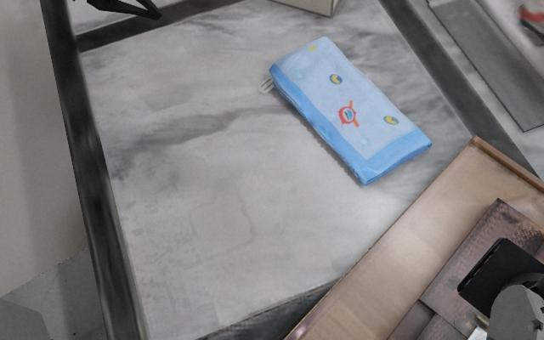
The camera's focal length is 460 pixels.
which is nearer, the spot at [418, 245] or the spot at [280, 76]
The spot at [418, 245], I think.
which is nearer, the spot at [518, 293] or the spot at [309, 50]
The spot at [518, 293], I think.
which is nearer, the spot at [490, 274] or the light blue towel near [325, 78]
The spot at [490, 274], I think.
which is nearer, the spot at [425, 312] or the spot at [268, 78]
The spot at [425, 312], I think.
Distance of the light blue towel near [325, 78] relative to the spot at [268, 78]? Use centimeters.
About 9.8 centimeters.
